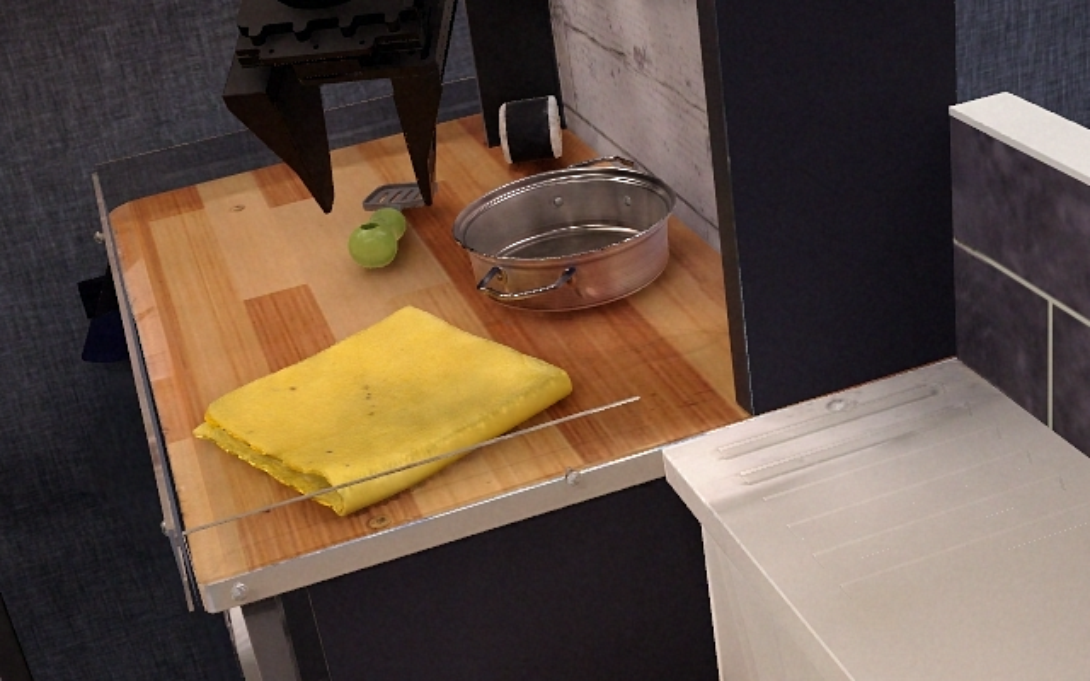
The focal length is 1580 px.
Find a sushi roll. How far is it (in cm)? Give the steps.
Position in the image: (532, 121)
Opposite edges: (525, 100), (535, 161)
Apparent size = sqrt((535 - 525)**2 + (161 - 100)**2) = 62 px
Actual size ~ 3.2 cm
Distance = focal length * actual size / apparent size = 1580 * 3.2 / 62 = 81.5 cm
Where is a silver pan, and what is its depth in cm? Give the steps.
Position in the image: (610, 230)
Opposite edges: (472, 265), (674, 210)
Apparent size = sqrt((674 - 472)**2 + (265 - 210)**2) = 209 px
Actual size ~ 8.8 cm
Distance = focal length * actual size / apparent size = 1580 * 8.8 / 209 = 66.5 cm
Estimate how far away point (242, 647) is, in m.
0.675
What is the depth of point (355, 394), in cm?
59.9
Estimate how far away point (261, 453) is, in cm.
56.6
